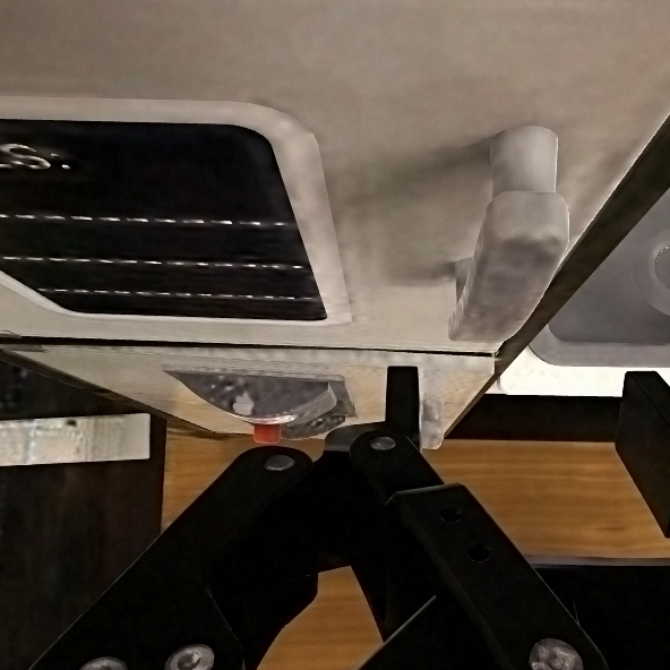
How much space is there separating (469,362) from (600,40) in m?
0.268

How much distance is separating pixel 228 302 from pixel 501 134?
6.53 inches

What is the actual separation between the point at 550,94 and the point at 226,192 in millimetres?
87

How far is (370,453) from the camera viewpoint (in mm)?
118

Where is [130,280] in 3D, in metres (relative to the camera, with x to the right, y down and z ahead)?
(-0.076, -0.020, 0.267)

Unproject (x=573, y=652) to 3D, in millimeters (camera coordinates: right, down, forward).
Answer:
(24, 33, 69)

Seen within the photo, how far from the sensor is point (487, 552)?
0.282 feet

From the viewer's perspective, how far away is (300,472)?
114mm

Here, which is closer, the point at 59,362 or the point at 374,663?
the point at 374,663

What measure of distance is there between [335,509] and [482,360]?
0.270 meters

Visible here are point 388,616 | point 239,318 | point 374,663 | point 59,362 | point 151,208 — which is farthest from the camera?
point 59,362

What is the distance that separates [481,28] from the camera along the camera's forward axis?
0.117 m

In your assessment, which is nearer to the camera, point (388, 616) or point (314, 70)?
point (388, 616)

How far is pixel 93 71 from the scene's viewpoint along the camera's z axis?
0.448ft

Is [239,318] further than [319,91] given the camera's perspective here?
Yes

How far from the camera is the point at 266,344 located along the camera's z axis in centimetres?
36.6

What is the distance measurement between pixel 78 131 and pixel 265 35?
0.058m

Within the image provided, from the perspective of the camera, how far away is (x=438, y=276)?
0.795 ft

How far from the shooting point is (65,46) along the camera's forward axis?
0.130 metres

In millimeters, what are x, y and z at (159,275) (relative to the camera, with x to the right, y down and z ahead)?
(-64, -21, 259)

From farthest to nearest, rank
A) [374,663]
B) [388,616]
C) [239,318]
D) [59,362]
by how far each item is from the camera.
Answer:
[59,362] → [239,318] → [388,616] → [374,663]

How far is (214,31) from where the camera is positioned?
0.401 ft

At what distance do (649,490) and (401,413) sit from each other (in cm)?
5.6
